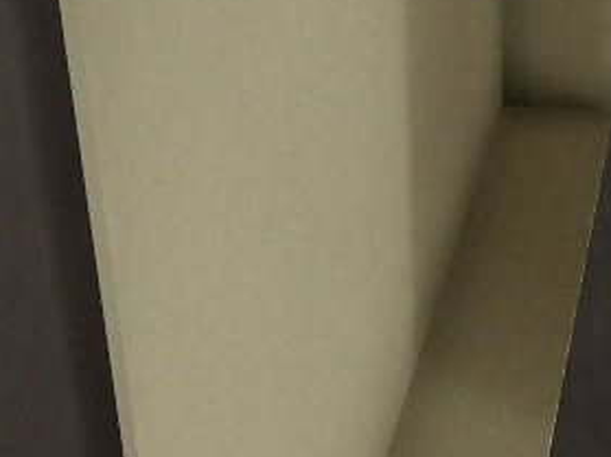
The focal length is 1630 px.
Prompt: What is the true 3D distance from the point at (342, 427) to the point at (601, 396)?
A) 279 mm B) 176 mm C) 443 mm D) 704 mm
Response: D)

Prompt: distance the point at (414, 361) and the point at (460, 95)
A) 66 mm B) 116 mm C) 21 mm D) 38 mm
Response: A)

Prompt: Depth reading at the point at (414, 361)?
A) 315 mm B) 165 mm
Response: A)

